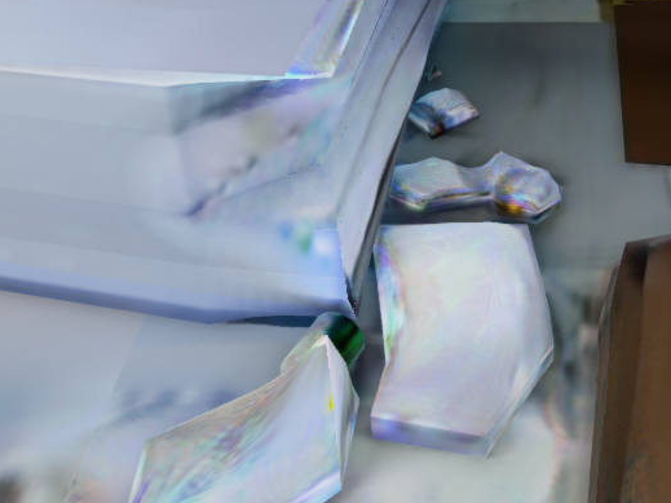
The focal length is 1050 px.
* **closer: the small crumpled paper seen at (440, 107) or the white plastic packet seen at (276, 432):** The white plastic packet
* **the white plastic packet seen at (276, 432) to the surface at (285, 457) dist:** 0.015 m
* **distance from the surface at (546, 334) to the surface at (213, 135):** 0.253 m
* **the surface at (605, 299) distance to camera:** 0.730 m
